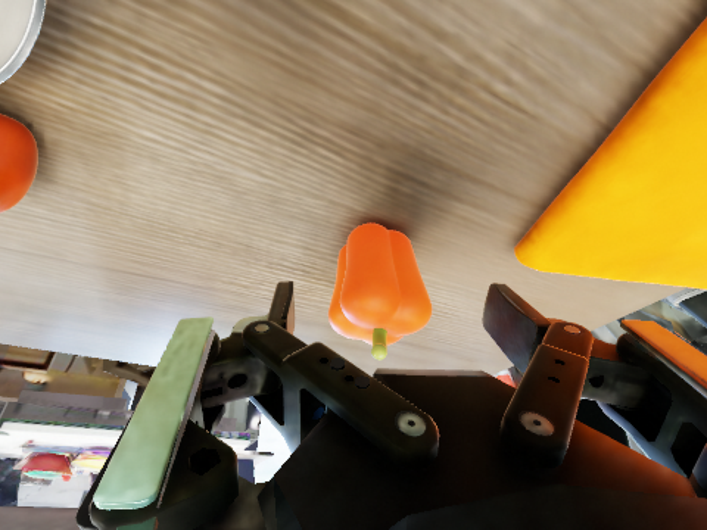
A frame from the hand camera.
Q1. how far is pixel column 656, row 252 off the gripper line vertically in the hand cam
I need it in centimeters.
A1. 1.3 cm up.

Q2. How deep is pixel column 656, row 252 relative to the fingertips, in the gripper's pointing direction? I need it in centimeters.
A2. About 1.7 cm.

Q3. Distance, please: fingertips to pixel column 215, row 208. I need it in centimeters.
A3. About 9.6 cm.

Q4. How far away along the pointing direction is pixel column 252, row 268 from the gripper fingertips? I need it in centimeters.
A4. About 5.5 cm.

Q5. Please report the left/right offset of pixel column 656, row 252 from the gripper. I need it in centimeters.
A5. 14.4 cm to the right.

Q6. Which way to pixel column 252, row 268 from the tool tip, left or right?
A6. Left.

